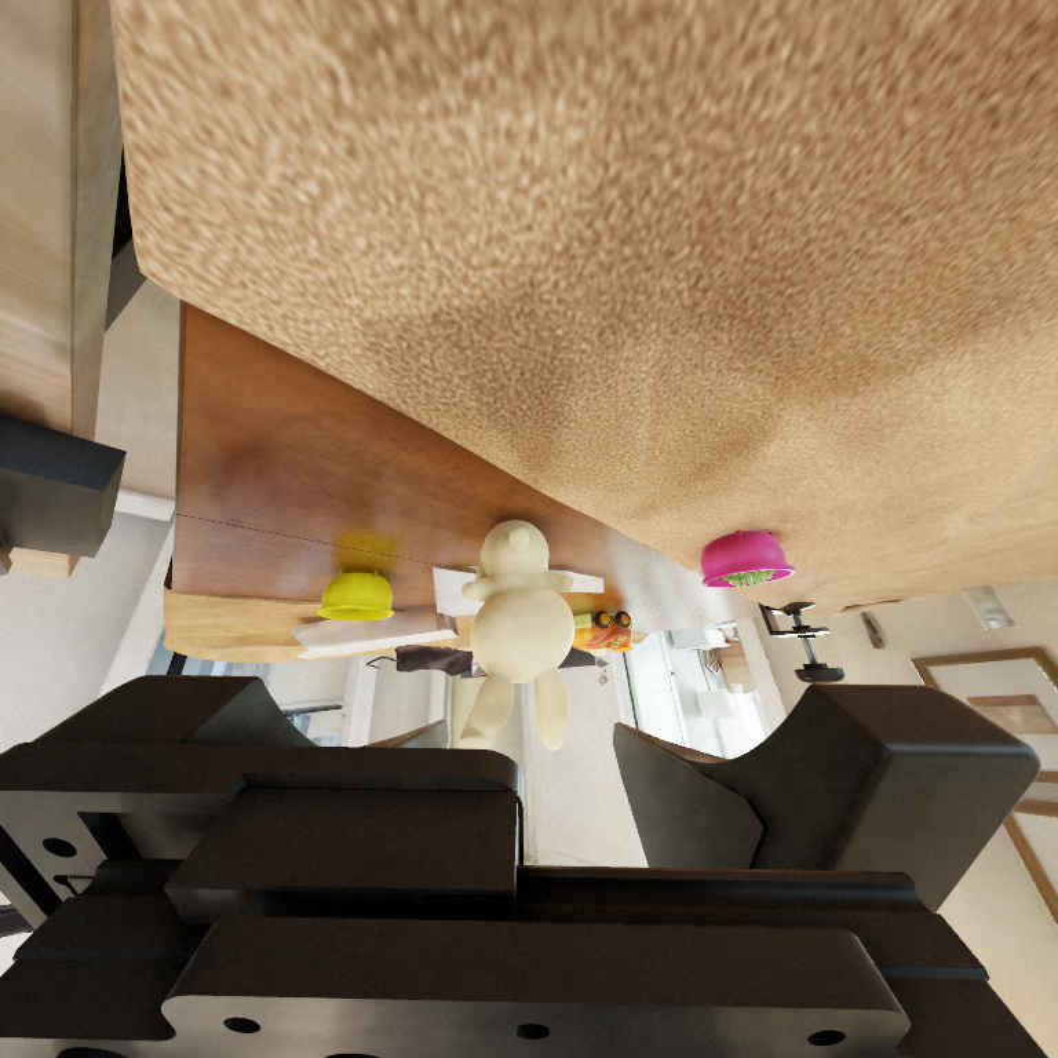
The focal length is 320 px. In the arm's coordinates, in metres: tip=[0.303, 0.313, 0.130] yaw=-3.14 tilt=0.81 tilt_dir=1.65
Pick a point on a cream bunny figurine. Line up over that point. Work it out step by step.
Cream bunny figurine: at (524, 605)
Going straight down, the gripper lands at: (516, 501)
Offset right in the image ~ 0.001 m
Offset up in the image ~ -0.014 m
Image right, in the arm's axes = (cos(yaw), sin(yaw)) = (cos(-3.14), sin(-3.14)) = (-1.000, -0.002)
Image up, in the arm's axes = (-sin(yaw), cos(yaw)) = (0.002, -1.000)
Move = offset right * image right + offset up * image up = 0.001 * (-1.000, -0.002) + (-0.014) * (0.002, -1.000) = (-0.001, 0.014) m
New position = tip + move = (0.303, 0.313) + (-0.001, 0.014) = (0.302, 0.327) m
Length of the move = sqrt((-0.001)**2 + 0.014**2) = 0.014 m
Already lined up (within 0.02 m)? 0.014 < 0.02, so yes
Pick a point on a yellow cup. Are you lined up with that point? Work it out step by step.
Yellow cup: at (364, 591)
Going straight down, the gripper lands at: (516, 501)
Offset right in the image ~ -0.130 m
Offset up in the image ~ -0.096 m
Image right, in the arm's axes = (cos(yaw), sin(yaw)) = (cos(-3.14), sin(-3.14)) = (-1.000, -0.002)
Image up, in the arm's axes = (-sin(yaw), cos(yaw)) = (0.002, -1.000)
Move = offset right * image right + offset up * image up = -0.130 * (-1.000, -0.002) + (-0.096) * (0.002, -1.000) = (0.130, 0.096) m
New position = tip + move = (0.303, 0.313) + (0.130, 0.096) = (0.433, 0.409) m
Length of the move = sqrt(0.130**2 + 0.096**2) = 0.162 m
Lined up (within 0.02 m)? 0.162 >= 0.02, so no
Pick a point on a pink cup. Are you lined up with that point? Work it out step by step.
Pink cup: at (756, 551)
Going straight down, the gripper lands at: (516, 501)
Offset right in the image ~ 0.165 m
Offset up in the image ~ -0.044 m
Image right, in the arm's axes = (cos(yaw), sin(yaw)) = (cos(-3.14), sin(-3.14)) = (-1.000, -0.002)
Image up, in the arm's axes = (-sin(yaw), cos(yaw)) = (0.002, -1.000)
Move = offset right * image right + offset up * image up = 0.165 * (-1.000, -0.002) + (-0.044) * (0.002, -1.000) = (-0.165, 0.044) m
New position = tip + move = (0.303, 0.313) + (-0.165, 0.044) = (0.138, 0.357) m
Length of the move = sqrt((-0.165)**2 + 0.044**2) = 0.171 m
Lined up (within 0.02 m)? 0.171 >= 0.02, so no
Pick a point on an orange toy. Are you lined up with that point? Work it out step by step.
Orange toy: at (591, 627)
Going straight down, the gripper lands at: (516, 501)
Offset right in the image ~ 0.109 m
Offset up in the image ~ -0.385 m
Image right, in the arm's axes = (cos(yaw), sin(yaw)) = (cos(-3.14), sin(-3.14)) = (-1.000, -0.002)
Image up, in the arm's axes = (-sin(yaw), cos(yaw)) = (0.002, -1.000)
Move = offset right * image right + offset up * image up = 0.109 * (-1.000, -0.002) + (-0.385) * (0.002, -1.000) = (-0.110, 0.385) m
New position = tip + move = (0.303, 0.313) + (-0.110, 0.385) = (0.193, 0.698) m
Length of the move = sqrt((-0.110)**2 + 0.385**2) = 0.400 m
Lined up (within 0.02 m)? 0.400 >= 0.02, so no
